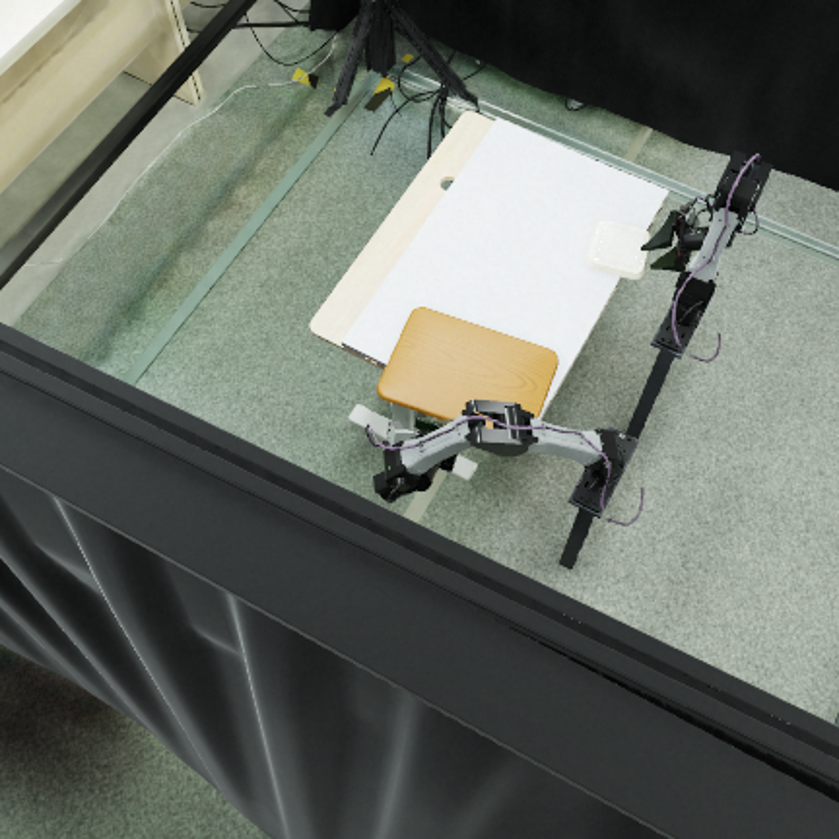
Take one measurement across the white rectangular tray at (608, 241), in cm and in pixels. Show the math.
Physical span ~ 14.9 cm
Edge pixels: (590, 242), (648, 257)
Span in pixels = sqrt((648 - 590)**2 + (257 - 242)**2) = 60 px
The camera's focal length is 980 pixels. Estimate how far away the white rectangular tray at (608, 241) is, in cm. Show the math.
Depth = focal length * physical span / span in pixels = 980 * 14.9 / 60 = 243.4 cm
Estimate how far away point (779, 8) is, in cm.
284.1
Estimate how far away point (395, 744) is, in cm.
122.0
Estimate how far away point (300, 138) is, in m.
3.411
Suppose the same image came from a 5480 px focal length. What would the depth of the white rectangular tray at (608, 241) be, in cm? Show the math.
Depth = focal length * physical span / span in pixels = 5480 * 14.9 / 60 = 1360.9 cm
